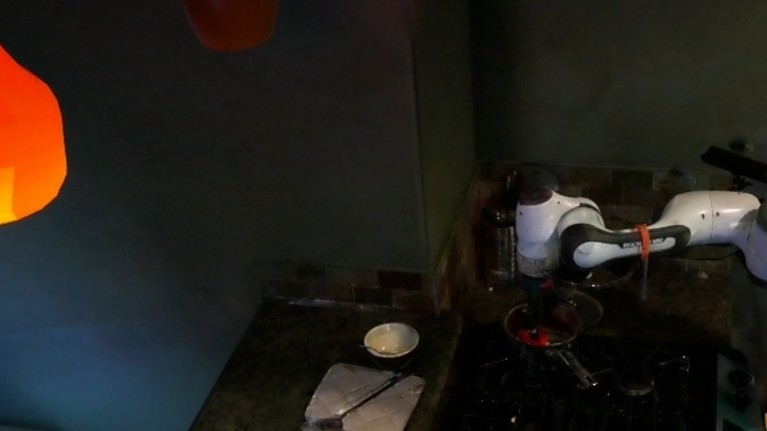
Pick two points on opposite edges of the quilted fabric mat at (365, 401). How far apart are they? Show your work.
True size: about 20.8 cm
Edge pixels: (314, 393), (412, 410)
Apparent size = sqrt((412 - 314)^2 + (410 - 393)^2) = 99 px
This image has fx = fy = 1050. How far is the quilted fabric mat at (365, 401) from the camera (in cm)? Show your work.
Distance = focal length * true size / apparent size = 1050 * 20.8 / 99 = 220.6 cm
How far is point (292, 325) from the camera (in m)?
2.374
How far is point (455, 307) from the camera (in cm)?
250.5
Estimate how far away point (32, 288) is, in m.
2.663
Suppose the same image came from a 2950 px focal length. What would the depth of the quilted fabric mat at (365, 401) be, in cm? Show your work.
Distance = focal length * true size / apparent size = 2950 * 20.8 / 99 = 619.8 cm
